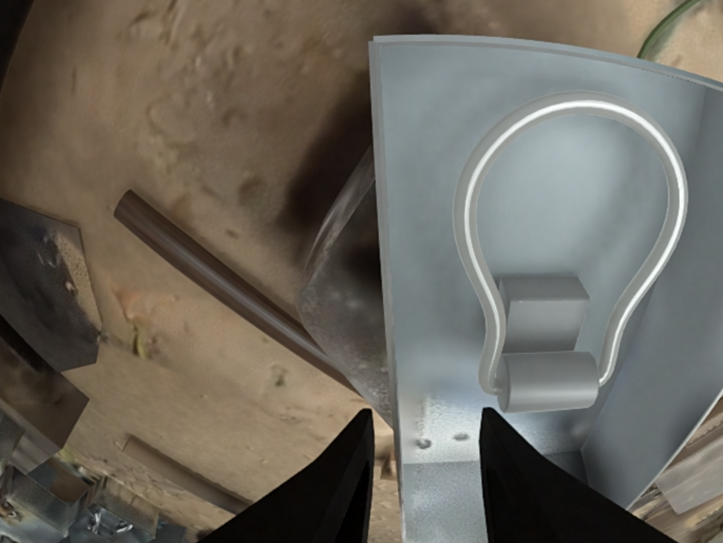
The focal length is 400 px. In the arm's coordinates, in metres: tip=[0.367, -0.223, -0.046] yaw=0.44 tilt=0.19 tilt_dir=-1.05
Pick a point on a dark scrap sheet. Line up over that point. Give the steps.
Dark scrap sheet: at (67, 323)
Where the gripper would land: (423, 338)
Error right in the image ≈ -0.264 m
Error up in the image ≈ -0.042 m, ignoring height (the point only appears above the landing spot because of the viewpoint)
Image right, in the arm's axes = (cos(yaw), sin(yaw)) = (cos(0.44), sin(0.44)) = (0.905, 0.426)
Image up, in the arm's axes = (-sin(yaw), cos(yaw)) = (-0.426, 0.905)
Move = error right × image right + error up × image up = -0.264 × (0.905, 0.426) + (-0.042) × (-0.426, 0.905) = (-0.221, -0.150) m
Goal = tip + move = (0.367, -0.223) + (-0.221, -0.150) = (0.146, -0.373) m
Length of the move = √((-0.221)² + (-0.150)²) = 0.267 m
Already lined up (within 0.02 m)? 0.267 ≥ 0.02, so no
